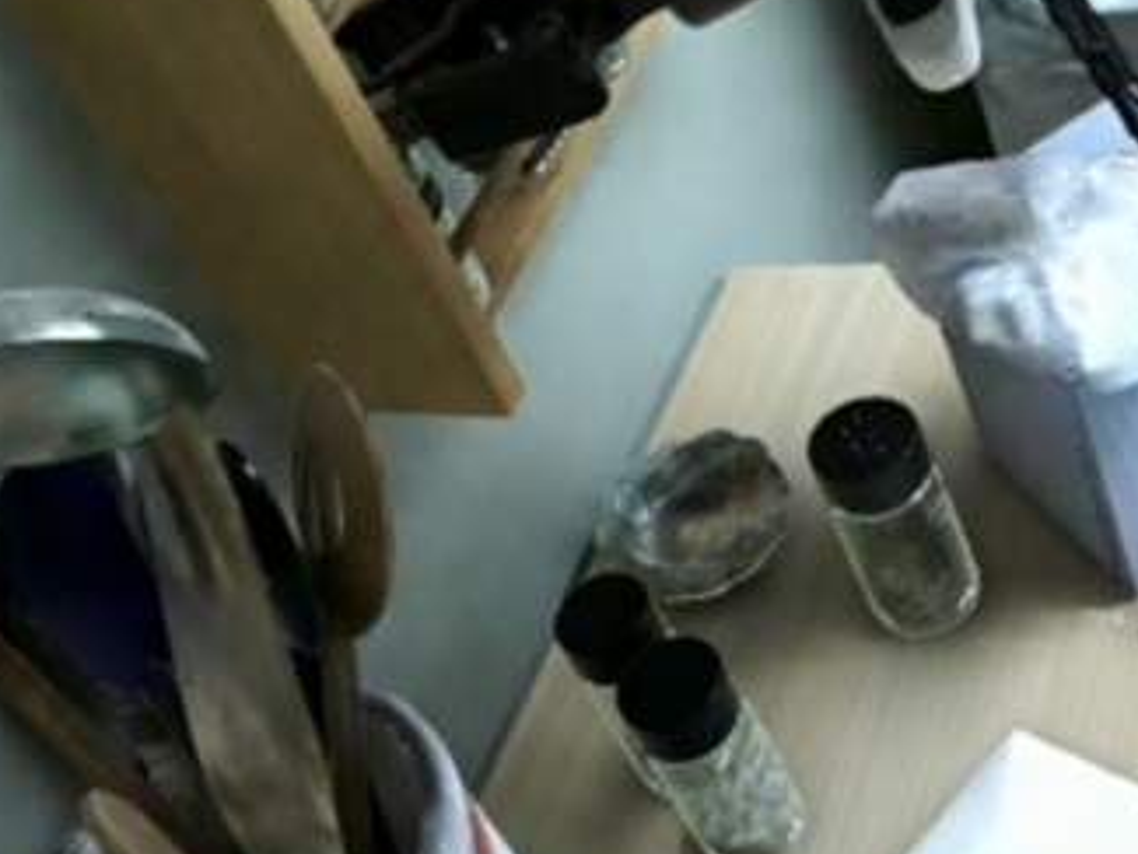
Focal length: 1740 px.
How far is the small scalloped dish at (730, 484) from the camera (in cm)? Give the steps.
Physical size ≈ 8.6 cm
Edges: (608, 563), (780, 468)
Size in the image = √((780 - 608)² + (563 - 468)²) = 196 px
Distance = focal length × physical size / size in the image = 1740 × 8.6 / 196 = 76.3 cm
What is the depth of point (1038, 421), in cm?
67.6
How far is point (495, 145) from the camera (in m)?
0.530
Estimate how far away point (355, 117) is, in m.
0.522
